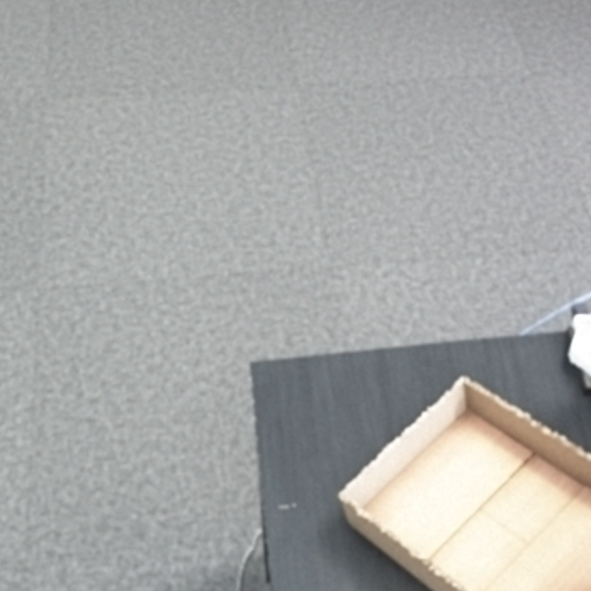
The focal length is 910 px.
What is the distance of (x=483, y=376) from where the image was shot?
2.985 ft

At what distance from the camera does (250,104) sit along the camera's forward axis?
74.87 inches

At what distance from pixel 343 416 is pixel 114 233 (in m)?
0.897

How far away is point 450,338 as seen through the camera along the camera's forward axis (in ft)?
4.964

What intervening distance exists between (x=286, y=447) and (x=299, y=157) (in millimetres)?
1031

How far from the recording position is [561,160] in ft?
5.921

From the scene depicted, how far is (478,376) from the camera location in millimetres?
910

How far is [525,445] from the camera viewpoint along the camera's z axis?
815 millimetres

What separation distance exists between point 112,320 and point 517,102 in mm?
957

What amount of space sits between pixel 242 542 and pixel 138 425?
0.258 meters

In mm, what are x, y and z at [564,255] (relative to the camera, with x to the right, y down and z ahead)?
(487, -71, 1639)

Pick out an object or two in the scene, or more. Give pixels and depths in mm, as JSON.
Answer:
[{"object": "brown cardboard box", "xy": [530, 496], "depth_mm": 781}]

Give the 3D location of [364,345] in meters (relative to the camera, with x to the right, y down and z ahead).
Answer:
(0.115, 0.085, 1.503)

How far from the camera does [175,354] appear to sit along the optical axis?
1.490 meters

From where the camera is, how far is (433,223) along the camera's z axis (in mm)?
1689
